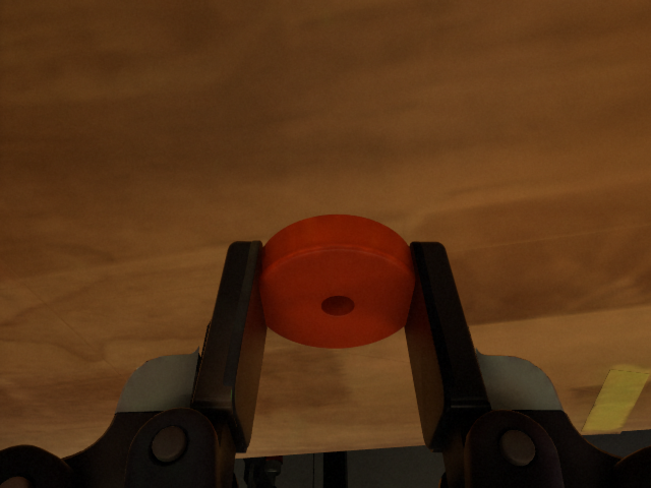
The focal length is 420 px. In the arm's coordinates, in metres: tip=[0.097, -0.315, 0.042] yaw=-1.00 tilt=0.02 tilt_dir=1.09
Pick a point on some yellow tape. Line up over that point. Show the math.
Yellow tape: pixel (608, 417)
Going straight down, the gripper lands at: (334, 141)
Error right in the picture ≈ 0.184 m
Error up in the picture ≈ -0.202 m
Picture right, in the arm's axes = (cos(yaw), sin(yaw)) = (cos(-1.00), sin(-1.00)) = (0.540, -0.841)
Picture up, in the arm's axes = (-sin(yaw), cos(yaw)) = (0.841, 0.540)
Move = error right × picture right + error up × picture up = 0.184 × (0.540, -0.841) + (-0.202) × (0.841, 0.540) = (-0.071, -0.264) m
Goal = tip + move = (0.097, -0.315) + (-0.071, -0.264) = (0.026, -0.579) m
Distance to move = √((-0.071)² + (-0.264)²) = 0.273 m
Already lined up (within 0.02 m)? 0.273 ≥ 0.02, so no
